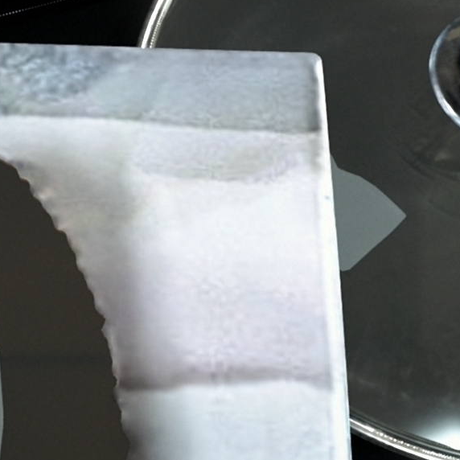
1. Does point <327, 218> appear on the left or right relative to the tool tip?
Looks like right.
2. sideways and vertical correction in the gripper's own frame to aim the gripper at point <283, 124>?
It's 0.7cm to the right and 2.2cm up in the gripper's frame.
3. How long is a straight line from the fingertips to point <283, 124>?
Looks like 3.6cm.
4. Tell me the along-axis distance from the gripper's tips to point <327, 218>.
It's 1.7cm.
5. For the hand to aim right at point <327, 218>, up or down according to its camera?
Shift up.
